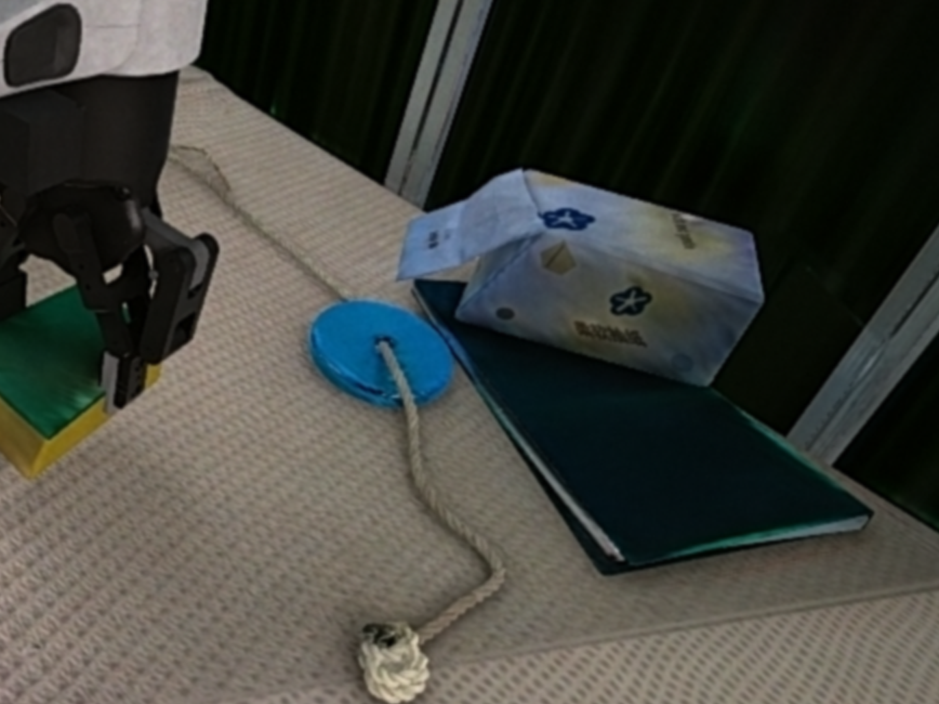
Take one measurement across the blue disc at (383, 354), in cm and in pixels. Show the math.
True size ≈ 10.2 cm
Edge pixels: (310, 330), (449, 377)
Apparent size = √((449 − 310)² + (377 − 330)²) = 147 px
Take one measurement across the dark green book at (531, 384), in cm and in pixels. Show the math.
True size ≈ 30.9 cm
Edge pixels: (411, 293), (747, 549)
Apparent size = √((747 − 411)² + (549 − 293)²) = 422 px
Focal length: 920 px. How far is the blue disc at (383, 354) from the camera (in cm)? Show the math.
Distance = focal length × true size ÷ apparent size = 920 × 10.2 ÷ 147 = 63.8 cm
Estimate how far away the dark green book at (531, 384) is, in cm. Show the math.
Distance = focal length × true size ÷ apparent size = 920 × 30.9 ÷ 422 = 67.4 cm
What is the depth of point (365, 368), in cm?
62.3
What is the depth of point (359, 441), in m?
0.586
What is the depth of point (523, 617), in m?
0.505
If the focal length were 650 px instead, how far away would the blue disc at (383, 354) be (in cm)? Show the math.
Distance = focal length × true size ÷ apparent size = 650 × 10.2 ÷ 147 = 45.1 cm
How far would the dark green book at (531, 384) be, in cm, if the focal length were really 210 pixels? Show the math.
Distance = focal length × true size ÷ apparent size = 210 × 30.9 ÷ 422 = 15.4 cm
